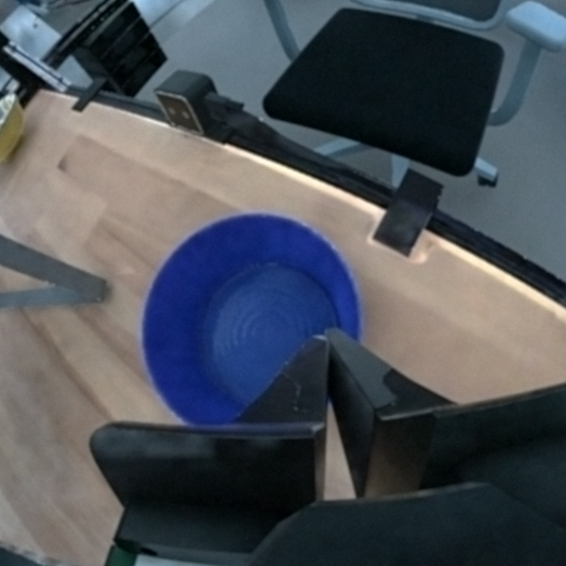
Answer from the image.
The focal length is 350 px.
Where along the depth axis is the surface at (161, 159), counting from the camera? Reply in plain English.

Its depth is about 28.0cm.

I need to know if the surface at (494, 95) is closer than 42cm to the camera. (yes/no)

no

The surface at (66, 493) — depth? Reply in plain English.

Its depth is about 21.9cm.

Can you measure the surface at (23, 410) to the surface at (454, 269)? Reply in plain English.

Approximately 37.8cm.

